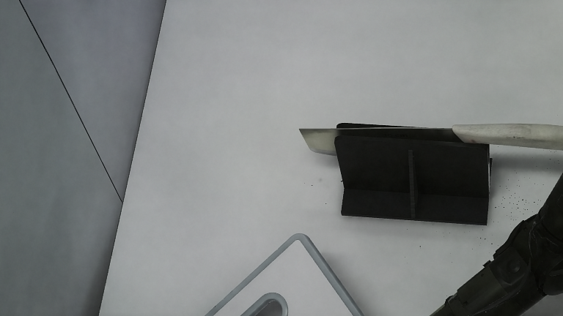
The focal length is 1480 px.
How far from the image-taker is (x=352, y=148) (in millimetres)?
1526

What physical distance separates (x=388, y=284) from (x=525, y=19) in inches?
14.18

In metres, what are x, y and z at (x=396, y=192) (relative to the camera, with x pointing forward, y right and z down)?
(1.607, 0.125, 0.038)

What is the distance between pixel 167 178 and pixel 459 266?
34.3cm

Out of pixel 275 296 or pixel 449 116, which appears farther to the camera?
pixel 449 116

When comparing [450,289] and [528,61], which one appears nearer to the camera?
[450,289]

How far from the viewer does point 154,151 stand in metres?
1.679

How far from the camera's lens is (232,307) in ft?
4.976

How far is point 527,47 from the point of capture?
167.6 centimetres

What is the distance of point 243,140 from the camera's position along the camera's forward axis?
1.670 m

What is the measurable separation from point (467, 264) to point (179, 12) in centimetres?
47.1

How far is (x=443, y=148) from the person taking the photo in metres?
1.499

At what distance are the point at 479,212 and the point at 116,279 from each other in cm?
39.9

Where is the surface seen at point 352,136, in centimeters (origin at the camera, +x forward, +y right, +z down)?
(151.2, 7.2, -2.2)

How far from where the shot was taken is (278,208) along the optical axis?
5.332ft

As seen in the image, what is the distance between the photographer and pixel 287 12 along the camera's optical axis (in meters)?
1.741

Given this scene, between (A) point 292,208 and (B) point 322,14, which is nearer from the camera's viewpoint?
(A) point 292,208

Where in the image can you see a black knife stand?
(420, 165)
